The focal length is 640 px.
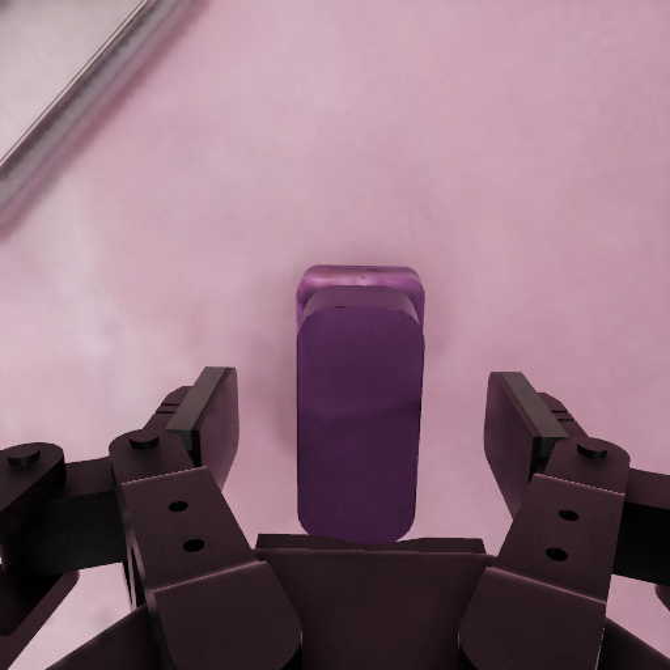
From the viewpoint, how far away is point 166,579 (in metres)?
0.07

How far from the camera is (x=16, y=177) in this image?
0.521ft

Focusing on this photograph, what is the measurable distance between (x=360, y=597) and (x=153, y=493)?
0.101 feet

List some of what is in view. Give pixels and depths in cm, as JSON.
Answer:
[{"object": "purple block", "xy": [338, 393], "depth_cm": 14.4}]

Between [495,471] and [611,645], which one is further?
[495,471]

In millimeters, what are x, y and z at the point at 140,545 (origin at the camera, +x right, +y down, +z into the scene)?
(-23, 25, 75)

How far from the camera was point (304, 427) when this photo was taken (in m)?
0.15

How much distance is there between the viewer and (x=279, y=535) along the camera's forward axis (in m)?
0.09

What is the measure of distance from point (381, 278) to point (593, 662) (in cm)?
11.3

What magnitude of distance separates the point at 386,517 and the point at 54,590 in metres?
0.08

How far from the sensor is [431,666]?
6.6 cm

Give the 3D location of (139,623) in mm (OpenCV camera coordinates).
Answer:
(-22, 32, 72)

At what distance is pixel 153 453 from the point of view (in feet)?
0.35

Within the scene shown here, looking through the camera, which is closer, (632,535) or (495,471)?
(632,535)

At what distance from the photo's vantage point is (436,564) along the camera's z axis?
0.08 m

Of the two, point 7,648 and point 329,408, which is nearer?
point 7,648

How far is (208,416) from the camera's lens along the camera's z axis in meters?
0.12
